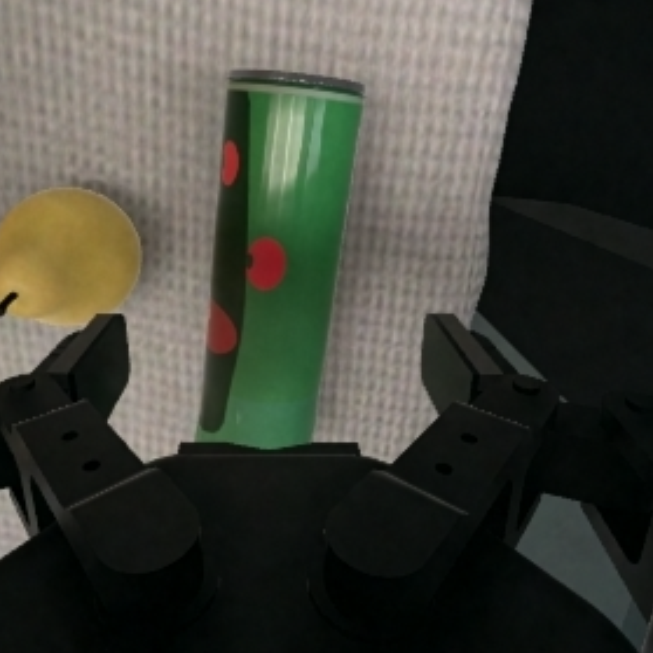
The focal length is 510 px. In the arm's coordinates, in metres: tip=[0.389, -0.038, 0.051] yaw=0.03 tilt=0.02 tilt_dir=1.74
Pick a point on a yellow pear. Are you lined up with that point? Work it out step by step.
Yellow pear: at (55, 275)
Spot straight below the gripper: (277, 256)
Gap right in the image ~ -0.097 m
Gap up in the image ~ -0.004 m
Image right, in the arm's axes = (cos(yaw), sin(yaw)) = (cos(0.03), sin(0.03)) = (1.000, 0.030)
Image up, in the arm's axes = (-sin(yaw), cos(yaw)) = (-0.030, 1.000)
Move = gap right * image right + gap up * image up = -0.097 * (1.000, 0.030) + (-0.004) * (-0.030, 1.000) = (-0.097, -0.007) m
Goal = tip + move = (0.389, -0.038) + (-0.097, -0.007) = (0.292, -0.045) m
Length of the move = sqrt((-0.097)**2 + (-0.007)**2) = 0.097 m
Lined up (within 0.02 m)? 0.097 >= 0.02, so no
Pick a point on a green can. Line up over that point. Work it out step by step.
Green can: at (263, 143)
Spot straight below the gripper: (277, 256)
Gap right in the image ~ -0.005 m
Gap up in the image ~ 0.050 m
Image right, in the arm's axes = (cos(yaw), sin(yaw)) = (cos(0.03), sin(0.03)) = (1.000, 0.030)
Image up, in the arm's axes = (-sin(yaw), cos(yaw)) = (-0.030, 1.000)
Move = gap right * image right + gap up * image up = -0.005 * (1.000, 0.030) + 0.050 * (-0.030, 1.000) = (-0.007, 0.050) m
Goal = tip + move = (0.389, -0.038) + (-0.007, 0.050) = (0.382, 0.012) m
Length of the move = sqrt((-0.007)**2 + 0.050**2) = 0.050 m
Already lined up (within 0.02 m)? 0.050 >= 0.02, so no
